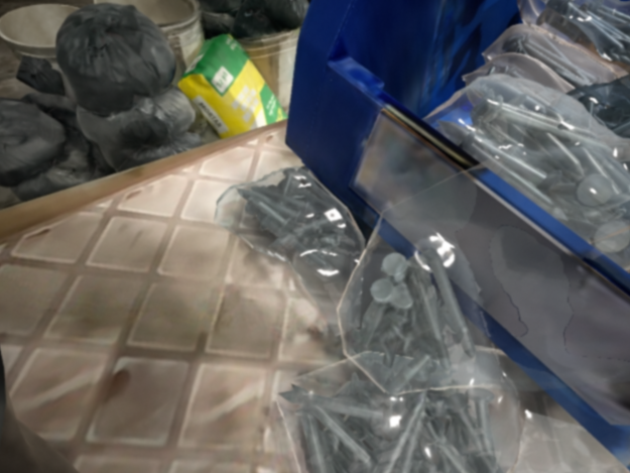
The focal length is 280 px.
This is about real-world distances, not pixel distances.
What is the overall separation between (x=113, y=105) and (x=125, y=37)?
20.1 centimetres

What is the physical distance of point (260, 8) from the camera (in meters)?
1.16

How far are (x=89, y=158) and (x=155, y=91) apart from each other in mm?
374

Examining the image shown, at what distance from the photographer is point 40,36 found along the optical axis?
3.583 feet

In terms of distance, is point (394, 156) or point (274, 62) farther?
point (274, 62)

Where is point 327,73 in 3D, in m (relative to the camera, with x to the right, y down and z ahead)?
(0.004, -0.043, 0.072)

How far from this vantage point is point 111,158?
38.71 inches

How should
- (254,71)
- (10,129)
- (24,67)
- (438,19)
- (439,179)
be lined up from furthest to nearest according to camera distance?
(254,71), (24,67), (10,129), (438,19), (439,179)

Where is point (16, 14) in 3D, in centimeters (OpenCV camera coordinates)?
(-104.0, -78.3, 101.0)

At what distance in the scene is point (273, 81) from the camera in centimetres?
140.2

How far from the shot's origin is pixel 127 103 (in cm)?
90.5

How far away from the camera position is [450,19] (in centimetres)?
9.5

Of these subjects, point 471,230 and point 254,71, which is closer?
point 471,230

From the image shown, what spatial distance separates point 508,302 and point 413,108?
102 mm

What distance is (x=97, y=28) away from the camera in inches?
29.94

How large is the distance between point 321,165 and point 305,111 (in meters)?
0.02

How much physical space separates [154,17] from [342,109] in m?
1.71

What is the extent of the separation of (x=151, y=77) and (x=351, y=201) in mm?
1073

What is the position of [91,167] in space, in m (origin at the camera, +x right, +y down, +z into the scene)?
(-0.805, -0.252, 1.053)

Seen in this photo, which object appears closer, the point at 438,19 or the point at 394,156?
the point at 394,156

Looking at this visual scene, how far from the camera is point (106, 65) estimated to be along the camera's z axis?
0.81 metres

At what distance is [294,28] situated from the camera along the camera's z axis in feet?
4.09

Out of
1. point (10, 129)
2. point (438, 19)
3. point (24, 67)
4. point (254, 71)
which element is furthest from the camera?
point (254, 71)
